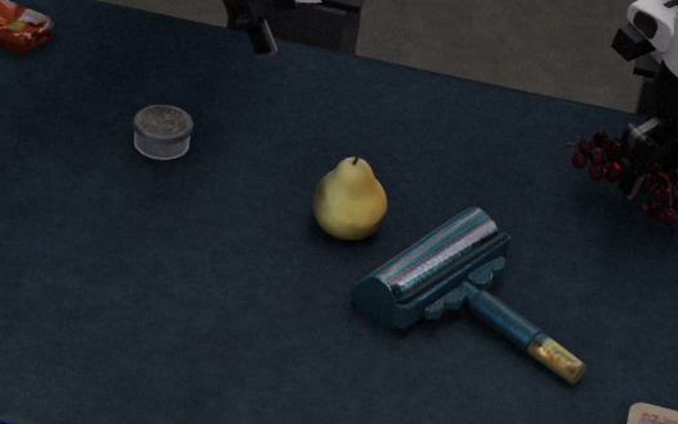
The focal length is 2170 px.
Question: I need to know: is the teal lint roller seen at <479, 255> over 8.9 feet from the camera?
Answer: nope

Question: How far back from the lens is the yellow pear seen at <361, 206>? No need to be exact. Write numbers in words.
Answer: seven feet

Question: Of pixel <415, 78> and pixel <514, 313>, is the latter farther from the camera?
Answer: nope

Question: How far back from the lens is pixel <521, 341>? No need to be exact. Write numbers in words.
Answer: seven feet

